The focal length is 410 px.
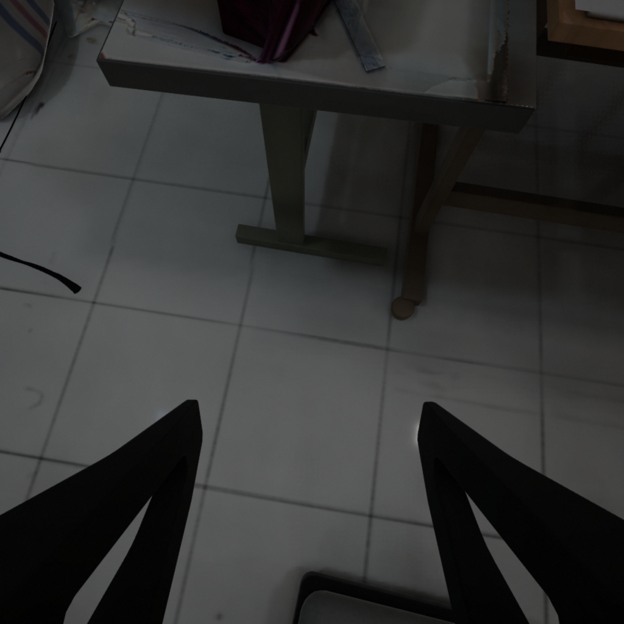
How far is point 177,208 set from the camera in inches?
46.10

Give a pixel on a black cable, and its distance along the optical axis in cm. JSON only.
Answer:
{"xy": [77, 289], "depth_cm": 108.4}

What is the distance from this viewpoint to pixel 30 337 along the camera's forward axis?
1047mm

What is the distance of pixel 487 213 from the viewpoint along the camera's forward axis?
118.2 centimetres

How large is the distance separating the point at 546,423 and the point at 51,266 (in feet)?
4.399

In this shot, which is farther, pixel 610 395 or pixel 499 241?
pixel 499 241

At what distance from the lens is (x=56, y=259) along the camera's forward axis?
1.116m

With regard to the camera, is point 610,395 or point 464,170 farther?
point 464,170

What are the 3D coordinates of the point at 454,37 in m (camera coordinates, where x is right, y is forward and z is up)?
(0.164, 0.471, 0.315)

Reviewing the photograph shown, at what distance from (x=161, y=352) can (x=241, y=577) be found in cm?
54.7

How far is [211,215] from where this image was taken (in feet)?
3.823

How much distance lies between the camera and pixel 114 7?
1.380 metres

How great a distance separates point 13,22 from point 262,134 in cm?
73.9

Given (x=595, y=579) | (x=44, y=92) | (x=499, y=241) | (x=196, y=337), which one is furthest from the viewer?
(x=44, y=92)

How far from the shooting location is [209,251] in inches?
44.50

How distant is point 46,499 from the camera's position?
0.206ft

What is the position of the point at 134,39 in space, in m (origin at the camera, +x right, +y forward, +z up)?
(-0.199, 0.462, 0.307)

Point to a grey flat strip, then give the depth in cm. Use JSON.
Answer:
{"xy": [356, 21], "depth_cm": 47.3}

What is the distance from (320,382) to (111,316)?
569mm
